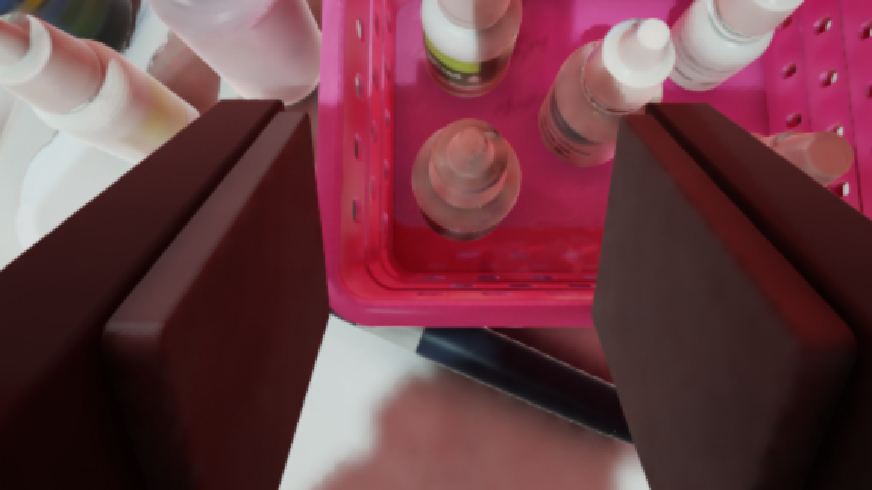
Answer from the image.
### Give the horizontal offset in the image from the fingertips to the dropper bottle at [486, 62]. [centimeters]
right 0.9

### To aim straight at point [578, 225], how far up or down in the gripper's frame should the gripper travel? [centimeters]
down 6.3

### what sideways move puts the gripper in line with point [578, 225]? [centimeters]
right 4.1

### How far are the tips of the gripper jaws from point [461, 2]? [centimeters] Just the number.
9.4

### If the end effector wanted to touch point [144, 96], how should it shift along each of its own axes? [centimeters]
left 8.4, down 1.4 and forward 9.5

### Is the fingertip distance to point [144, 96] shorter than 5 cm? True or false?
False.

